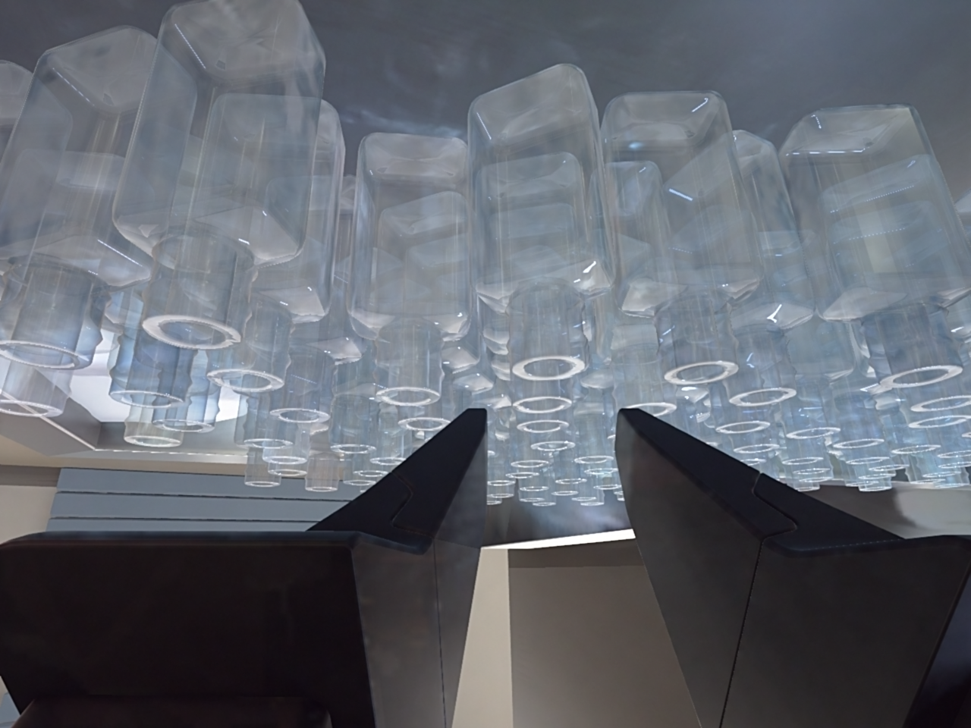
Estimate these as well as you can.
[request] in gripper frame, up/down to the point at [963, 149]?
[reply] up: 5.3 cm
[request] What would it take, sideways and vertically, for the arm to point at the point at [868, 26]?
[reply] right: 8.1 cm, up: 8.2 cm
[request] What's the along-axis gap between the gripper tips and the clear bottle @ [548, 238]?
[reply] 3.0 cm
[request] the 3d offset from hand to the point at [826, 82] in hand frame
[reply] right: 8.0 cm, up: 7.1 cm, forward: 7.4 cm
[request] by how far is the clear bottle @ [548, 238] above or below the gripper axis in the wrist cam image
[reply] up: 3.5 cm
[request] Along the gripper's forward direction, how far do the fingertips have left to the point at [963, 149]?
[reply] 9.7 cm
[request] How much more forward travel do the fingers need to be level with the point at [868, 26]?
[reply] 6.2 cm
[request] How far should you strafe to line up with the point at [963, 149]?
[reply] right: 14.1 cm
